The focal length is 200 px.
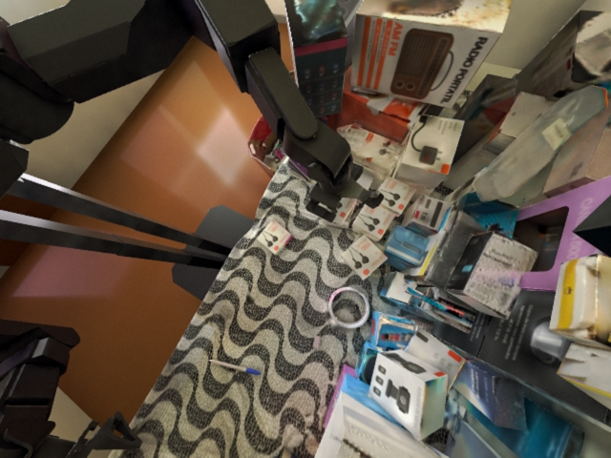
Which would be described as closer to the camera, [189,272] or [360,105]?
[360,105]

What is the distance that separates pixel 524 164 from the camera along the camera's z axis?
362 millimetres

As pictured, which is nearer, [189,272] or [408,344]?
[408,344]

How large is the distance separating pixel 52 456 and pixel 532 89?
3.724ft

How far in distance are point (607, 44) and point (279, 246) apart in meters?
0.742

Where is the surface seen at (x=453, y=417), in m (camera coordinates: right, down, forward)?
(0.330, 0.420, 0.445)

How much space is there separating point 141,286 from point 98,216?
54.15 inches

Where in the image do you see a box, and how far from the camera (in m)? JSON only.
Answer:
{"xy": [443, 226], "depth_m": 0.433}

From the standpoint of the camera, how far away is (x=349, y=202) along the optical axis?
19.71 inches

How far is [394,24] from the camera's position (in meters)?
0.348

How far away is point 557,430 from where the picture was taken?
281mm

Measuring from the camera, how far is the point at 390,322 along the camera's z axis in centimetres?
43.8

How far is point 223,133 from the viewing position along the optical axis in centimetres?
191.5

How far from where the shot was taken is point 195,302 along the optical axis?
1.518m

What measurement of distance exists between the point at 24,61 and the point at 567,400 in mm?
783

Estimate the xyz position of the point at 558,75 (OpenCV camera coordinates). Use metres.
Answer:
(0.472, -0.286, 0.373)

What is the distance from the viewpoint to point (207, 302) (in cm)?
58.1

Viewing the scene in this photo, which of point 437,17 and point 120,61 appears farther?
point 437,17
